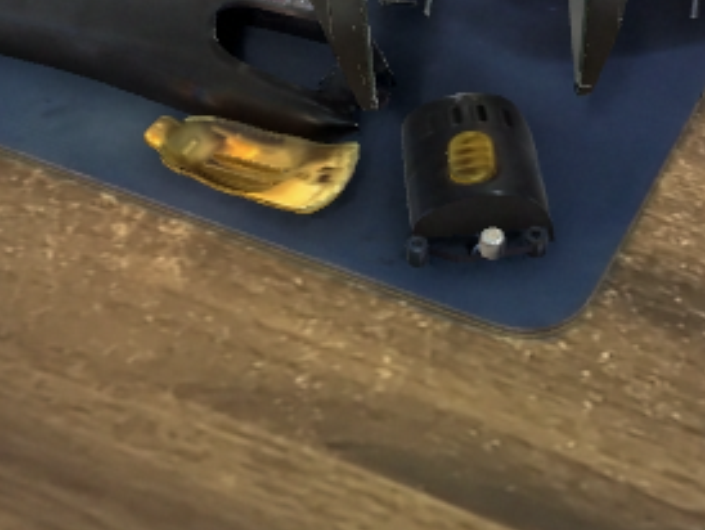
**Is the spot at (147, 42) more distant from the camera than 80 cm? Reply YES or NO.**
NO

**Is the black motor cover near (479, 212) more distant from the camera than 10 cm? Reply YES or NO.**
YES

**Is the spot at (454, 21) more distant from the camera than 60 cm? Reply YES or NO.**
NO

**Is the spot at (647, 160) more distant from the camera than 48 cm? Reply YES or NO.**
NO

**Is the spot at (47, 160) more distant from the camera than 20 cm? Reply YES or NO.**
YES

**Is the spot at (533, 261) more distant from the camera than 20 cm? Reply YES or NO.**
YES

